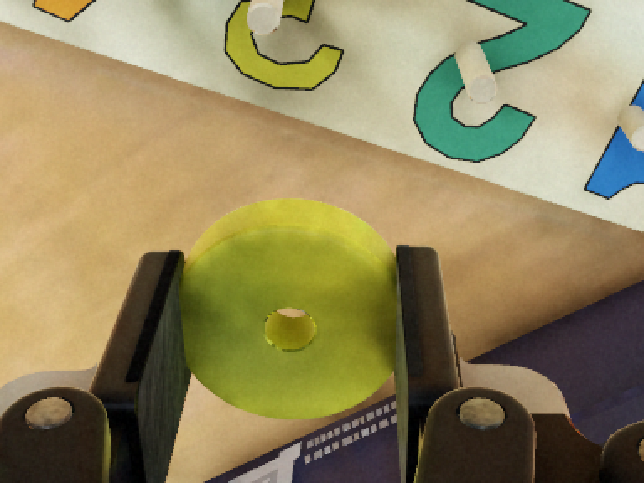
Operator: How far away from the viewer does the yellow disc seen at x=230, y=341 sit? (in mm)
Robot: Depth: 145 mm.
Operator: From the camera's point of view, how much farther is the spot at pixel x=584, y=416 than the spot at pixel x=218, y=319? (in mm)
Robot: 73 mm behind.
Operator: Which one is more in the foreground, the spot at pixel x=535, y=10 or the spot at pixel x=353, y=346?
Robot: The closer one is the spot at pixel x=353, y=346.
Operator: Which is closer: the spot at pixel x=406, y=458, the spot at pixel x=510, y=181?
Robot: The spot at pixel x=406, y=458, I think.
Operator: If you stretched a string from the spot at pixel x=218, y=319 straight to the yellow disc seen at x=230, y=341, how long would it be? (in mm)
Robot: Best guess: 4 mm.
